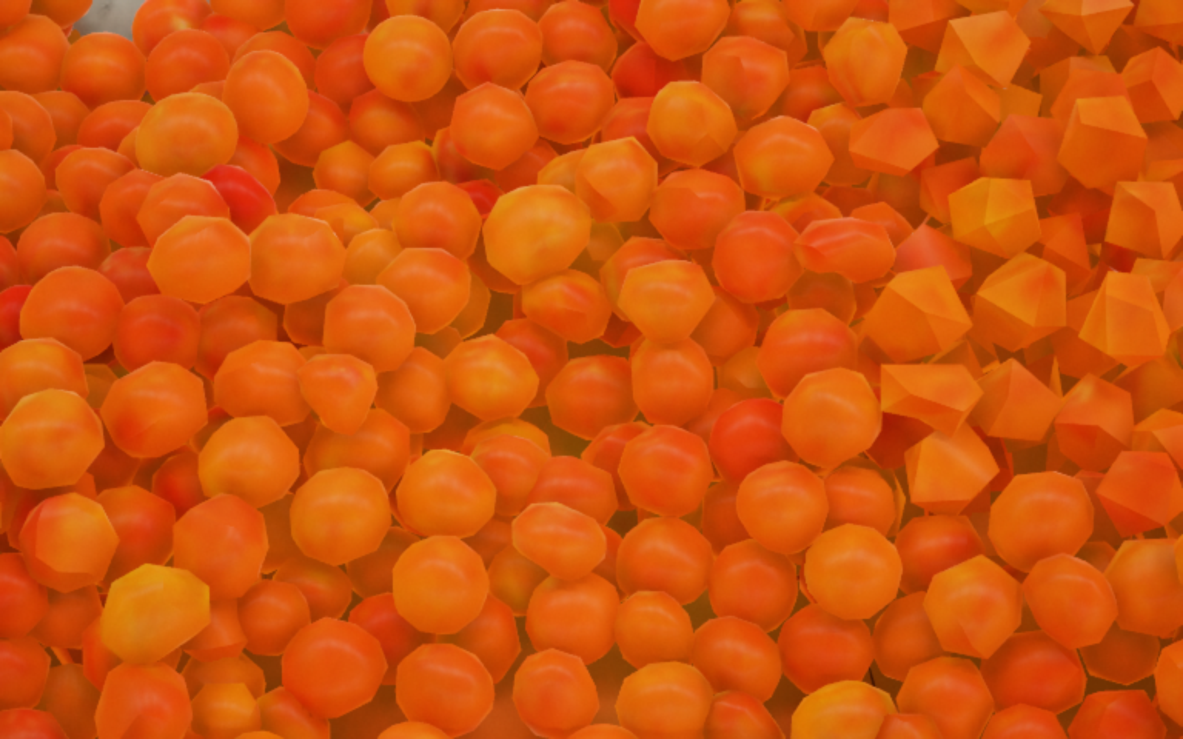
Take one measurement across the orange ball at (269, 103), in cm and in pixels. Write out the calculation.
Physical span: about 3.0 cm
Endpoints: (245, 55), (286, 138)
Span in pixels = sqrt((286 - 245)^2 + (138 - 55)^2) = 93 px
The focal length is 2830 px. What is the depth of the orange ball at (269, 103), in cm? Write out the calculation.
Distance from the camera = focal length * physical span / span in pixels = 2830 * 3.0 / 93 = 91.3 cm
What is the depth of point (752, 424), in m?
0.85
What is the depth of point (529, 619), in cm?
84.2
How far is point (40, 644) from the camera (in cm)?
85.0
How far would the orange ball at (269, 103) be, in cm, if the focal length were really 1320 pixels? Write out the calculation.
Distance from the camera = focal length * physical span / span in pixels = 1320 * 3.0 / 93 = 42.6 cm
